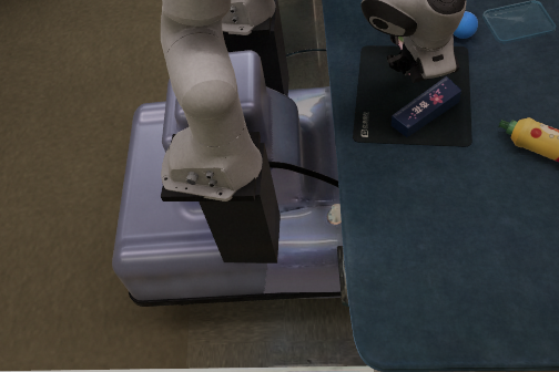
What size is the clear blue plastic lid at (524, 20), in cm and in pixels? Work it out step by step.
True size: about 14.6 cm
Endpoints: (489, 28), (548, 15)
Apparent size = sqrt((548 - 489)^2 + (28 - 15)^2) = 60 px
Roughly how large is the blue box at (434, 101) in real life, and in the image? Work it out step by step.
True size: about 16.3 cm
Endpoints: (396, 129), (456, 86)
Apparent size = sqrt((456 - 396)^2 + (129 - 86)^2) = 74 px
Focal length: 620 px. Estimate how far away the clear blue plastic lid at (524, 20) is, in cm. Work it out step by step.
Distance from the camera = focal length * true size / apparent size = 620 * 14.6 / 60 = 150.9 cm
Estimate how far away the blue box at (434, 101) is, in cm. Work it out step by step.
Distance from the camera = focal length * true size / apparent size = 620 * 16.3 / 74 = 136.6 cm
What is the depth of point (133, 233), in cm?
173.4
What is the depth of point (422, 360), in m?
1.071
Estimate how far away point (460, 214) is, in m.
1.220
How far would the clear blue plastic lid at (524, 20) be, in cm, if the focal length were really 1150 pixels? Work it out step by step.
Distance from the camera = focal length * true size / apparent size = 1150 * 14.6 / 60 = 279.8 cm
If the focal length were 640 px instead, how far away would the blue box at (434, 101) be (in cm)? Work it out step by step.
Distance from the camera = focal length * true size / apparent size = 640 * 16.3 / 74 = 141.0 cm
